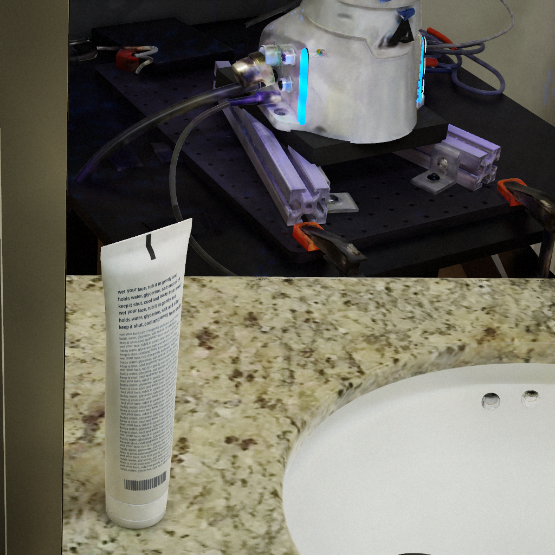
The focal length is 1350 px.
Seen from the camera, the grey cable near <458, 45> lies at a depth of 1.65 meters.
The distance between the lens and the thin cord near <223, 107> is 1.37 meters.
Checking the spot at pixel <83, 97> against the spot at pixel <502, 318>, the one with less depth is the spot at pixel <502, 318>.
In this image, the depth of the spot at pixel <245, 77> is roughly 1.40 meters.
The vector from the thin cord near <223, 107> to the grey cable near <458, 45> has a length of 0.40 meters.
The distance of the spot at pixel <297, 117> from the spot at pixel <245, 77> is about 0.07 meters.
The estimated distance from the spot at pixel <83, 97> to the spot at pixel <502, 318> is 0.70 meters.
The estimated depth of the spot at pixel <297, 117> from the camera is 1.38 meters.
